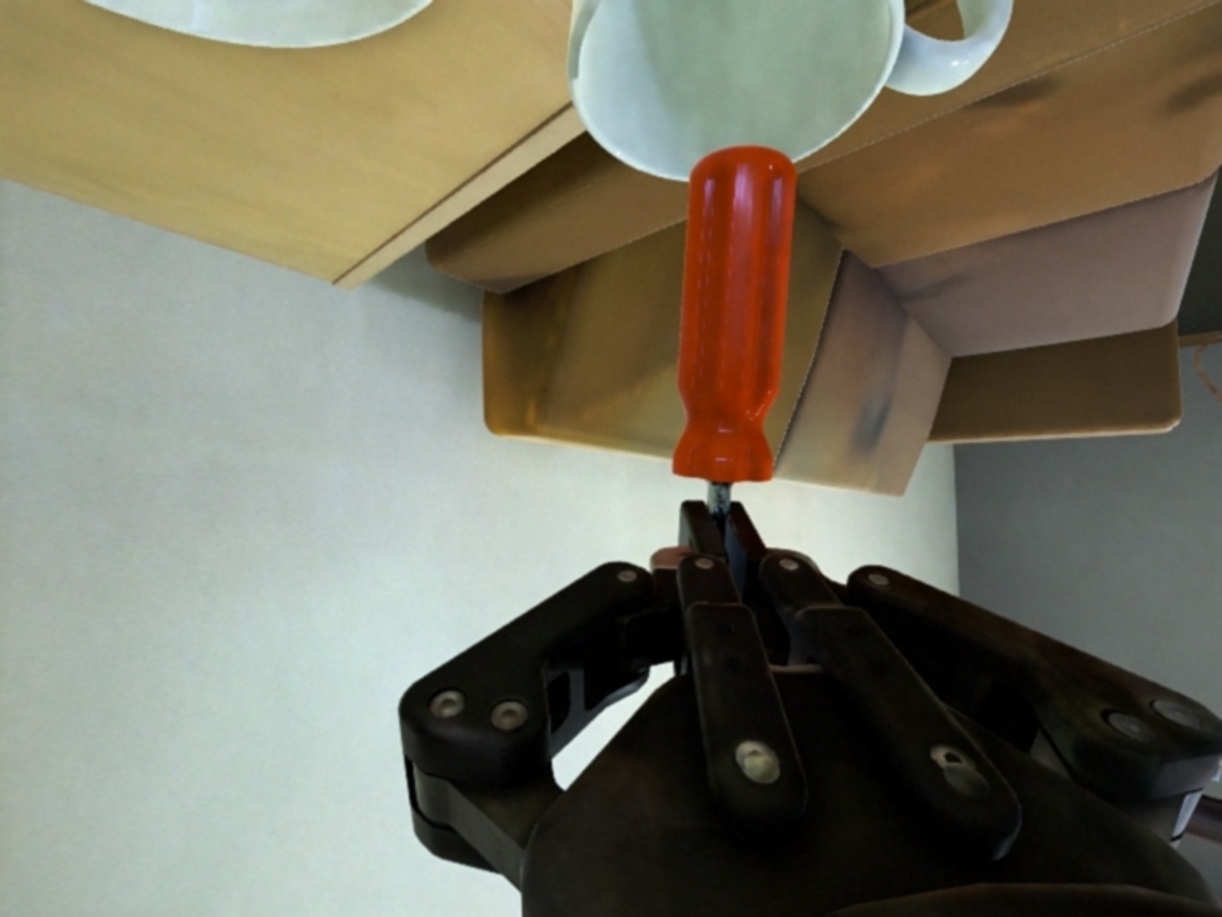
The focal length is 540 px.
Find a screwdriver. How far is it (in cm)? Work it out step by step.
Position in the image: (747, 322)
Edges: (679, 341), (782, 347)
Span in pixels = √((782 - 679)² + (347 - 341)²) = 103 px
Real span ≈ 2.7 cm
Distance from the camera = focal length × real span / span in pixels = 540 × 2.7 / 103 = 14.2 cm
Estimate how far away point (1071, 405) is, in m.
1.46
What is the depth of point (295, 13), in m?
0.24
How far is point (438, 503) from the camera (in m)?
0.82
